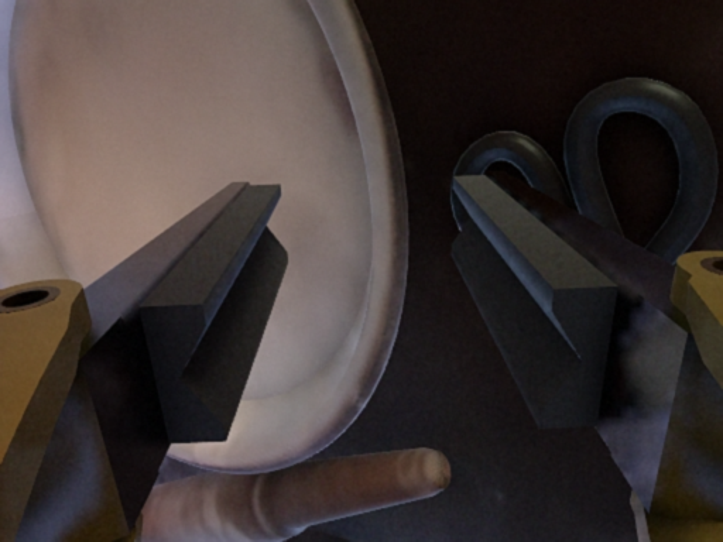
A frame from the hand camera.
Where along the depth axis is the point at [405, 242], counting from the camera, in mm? 115 mm
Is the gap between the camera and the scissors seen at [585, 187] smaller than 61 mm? No
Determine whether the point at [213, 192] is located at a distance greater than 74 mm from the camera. Yes
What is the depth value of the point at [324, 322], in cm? 16.1 cm
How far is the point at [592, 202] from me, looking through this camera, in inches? 5.8 in
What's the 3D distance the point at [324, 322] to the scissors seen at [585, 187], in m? 0.087 m
